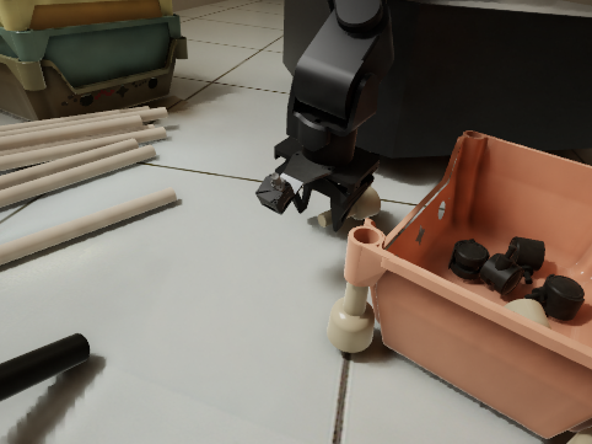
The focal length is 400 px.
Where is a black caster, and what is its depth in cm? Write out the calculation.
Location: (507, 274)
Endpoints: (491, 256), (518, 282)
Apparent size = √((518 − 491)² + (282 − 256)²) = 37 px
Actual size ≈ 3.8 cm
Depth = focal length × actual size / apparent size = 400 × 3.8 / 37 = 41.1 cm
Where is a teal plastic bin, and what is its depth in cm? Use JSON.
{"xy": [112, 59], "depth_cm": 69.1}
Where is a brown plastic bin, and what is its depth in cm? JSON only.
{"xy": [23, 96], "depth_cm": 61.5}
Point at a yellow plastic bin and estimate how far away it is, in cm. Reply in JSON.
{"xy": [105, 7], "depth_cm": 65.4}
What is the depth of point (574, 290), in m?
0.395
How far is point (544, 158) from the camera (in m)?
0.472
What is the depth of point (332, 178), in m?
0.406
